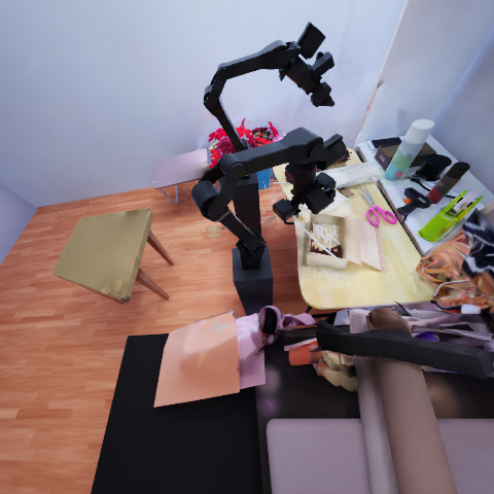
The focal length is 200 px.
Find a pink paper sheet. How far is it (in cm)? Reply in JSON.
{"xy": [251, 376], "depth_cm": 50.5}
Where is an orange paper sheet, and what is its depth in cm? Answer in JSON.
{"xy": [202, 358], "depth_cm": 60.4}
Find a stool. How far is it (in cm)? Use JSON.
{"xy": [101, 270], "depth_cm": 88.4}
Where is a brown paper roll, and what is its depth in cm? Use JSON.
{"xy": [404, 437], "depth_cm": 33.3}
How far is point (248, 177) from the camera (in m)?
1.001
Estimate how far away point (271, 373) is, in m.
0.543
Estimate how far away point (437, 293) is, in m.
0.567
